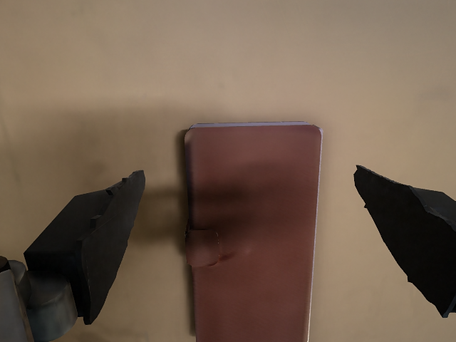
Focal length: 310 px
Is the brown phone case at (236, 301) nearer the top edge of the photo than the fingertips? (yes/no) No.
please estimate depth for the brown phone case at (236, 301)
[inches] About 8.7in.
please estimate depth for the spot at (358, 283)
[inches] About 9.5in.
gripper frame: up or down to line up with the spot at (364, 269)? Down.
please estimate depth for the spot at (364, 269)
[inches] About 9.4in.
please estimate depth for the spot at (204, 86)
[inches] About 7.8in.
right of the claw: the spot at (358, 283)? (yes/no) Yes.
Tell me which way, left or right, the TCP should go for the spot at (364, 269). Right.
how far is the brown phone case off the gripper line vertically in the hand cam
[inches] Down 4.8in.
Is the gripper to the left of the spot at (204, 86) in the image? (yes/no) No.
